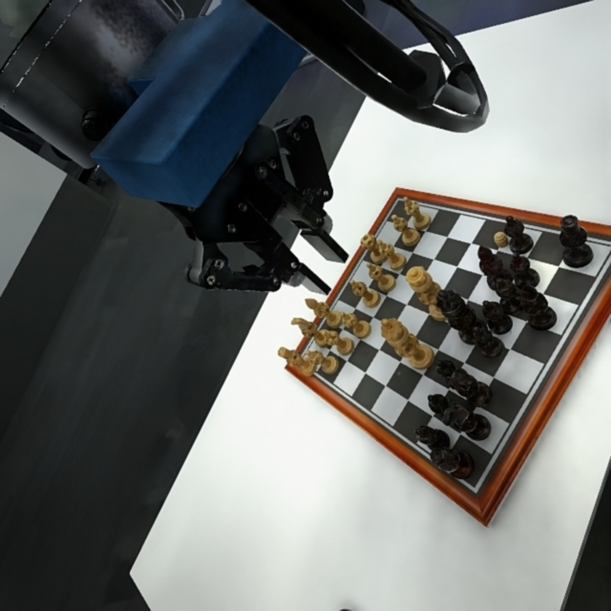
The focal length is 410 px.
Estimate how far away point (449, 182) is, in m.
0.67
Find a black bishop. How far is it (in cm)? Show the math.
Position in the image: (484, 253)
Opposite edges: (481, 271), (501, 260)
Size in pixels = √((501 − 481)² + (271 − 260)²) = 23 px
Real size ≈ 2.6 cm
Depth = focal length × real size ÷ size in pixels = 410 × 2.6 ÷ 23 = 46.3 cm
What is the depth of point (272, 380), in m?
0.72
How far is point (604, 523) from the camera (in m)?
0.94
